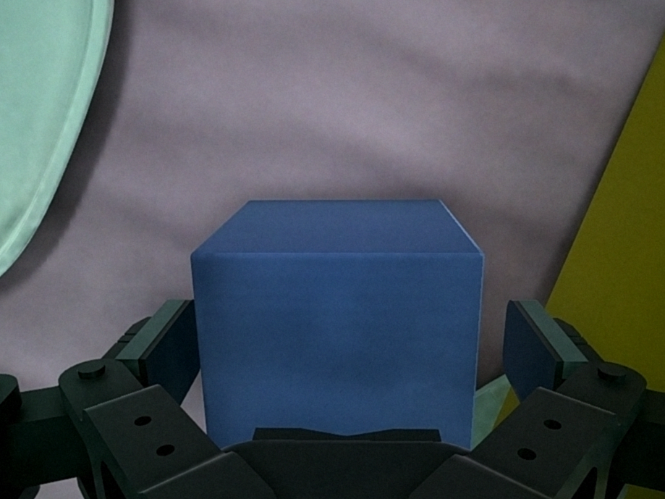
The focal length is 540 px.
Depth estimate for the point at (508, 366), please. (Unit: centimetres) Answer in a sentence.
The camera sees the point at (508, 366) at a depth of 14.4 centimetres.

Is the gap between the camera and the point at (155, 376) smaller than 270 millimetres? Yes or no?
Yes

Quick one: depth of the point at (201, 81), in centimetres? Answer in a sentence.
The distance between the lens and the point at (201, 81) is 17.3 centimetres.

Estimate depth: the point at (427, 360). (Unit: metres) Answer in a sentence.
The point at (427, 360) is at a depth of 0.127 metres.

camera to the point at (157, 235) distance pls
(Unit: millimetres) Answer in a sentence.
Looking through the camera, the point at (157, 235) is about 195 millimetres away.

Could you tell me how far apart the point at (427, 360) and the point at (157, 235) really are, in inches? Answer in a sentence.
The distance separating the point at (427, 360) and the point at (157, 235) is roughly 4.5 inches.

